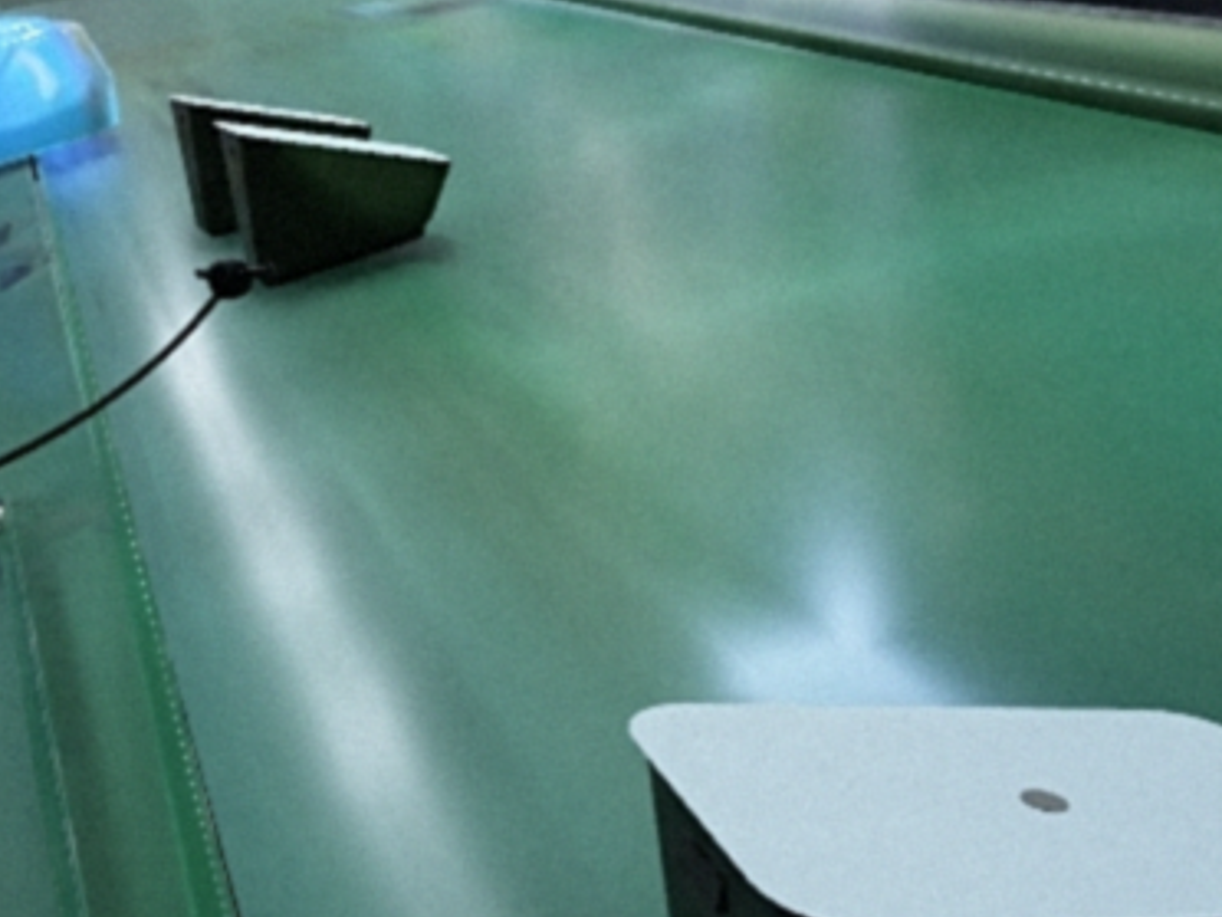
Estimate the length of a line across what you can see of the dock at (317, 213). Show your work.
Real span ≈ 5.9 cm
Edges: (233, 203), (423, 227)
Span in the image = √((423 − 233)² + (227 − 203)²) = 192 px
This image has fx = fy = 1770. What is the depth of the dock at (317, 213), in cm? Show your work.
Distance from the camera = focal length × real span ÷ span in the image = 1770 × 5.9 ÷ 192 = 54.4 cm
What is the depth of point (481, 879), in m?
0.227
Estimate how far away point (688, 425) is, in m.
0.374
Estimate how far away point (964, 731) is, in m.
0.168
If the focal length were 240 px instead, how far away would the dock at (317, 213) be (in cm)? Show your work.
Distance from the camera = focal length × real span ÷ span in the image = 240 × 5.9 ÷ 192 = 7.4 cm
